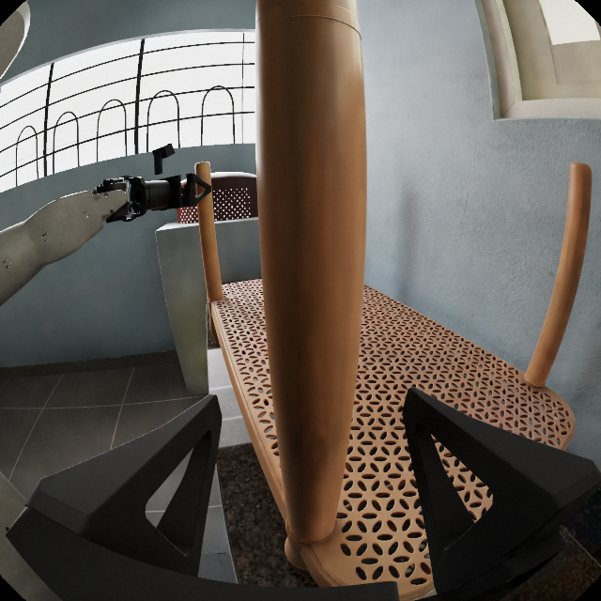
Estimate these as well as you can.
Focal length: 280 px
Across and up/down, how far is the spot at [351, 500] from where the TCP is pointing?

4.3 cm to the right, 17.7 cm down

Left or right: where is the spot at [584, 170] relative to the jaws?

Right

I'm aiming for the spot at [439, 398]: left or right from here?

Right

